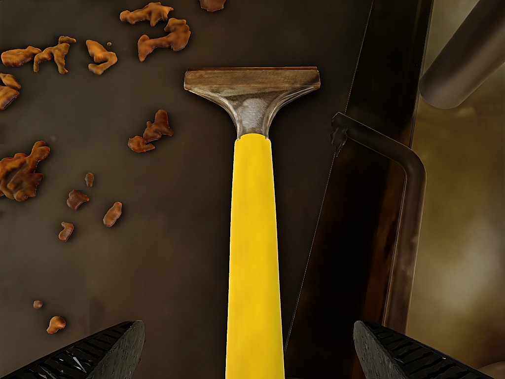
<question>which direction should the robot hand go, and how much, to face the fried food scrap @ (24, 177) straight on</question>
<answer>Left: 148mm and up: 36mm.</answer>
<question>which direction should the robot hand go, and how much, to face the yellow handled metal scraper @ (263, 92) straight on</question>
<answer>Right: 9mm and up: 91mm.</answer>
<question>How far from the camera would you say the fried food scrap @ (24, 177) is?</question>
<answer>209mm.</answer>
